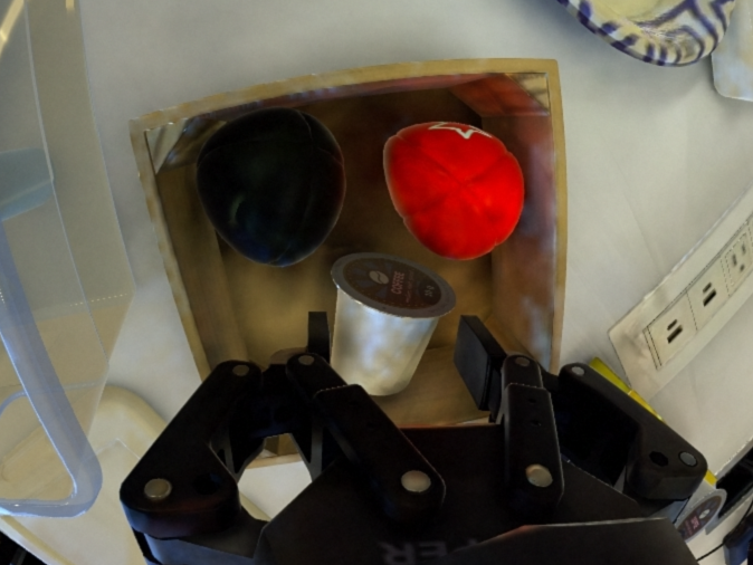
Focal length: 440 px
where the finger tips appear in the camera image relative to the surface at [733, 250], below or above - below
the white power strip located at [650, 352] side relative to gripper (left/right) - right
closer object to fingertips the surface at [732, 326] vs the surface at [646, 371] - the surface at [646, 371]
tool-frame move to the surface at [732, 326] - 275 mm right; 18 mm down; 40 mm forward
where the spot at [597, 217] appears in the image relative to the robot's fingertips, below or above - above
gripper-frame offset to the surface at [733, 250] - 243 mm right; 39 mm up; 36 mm forward
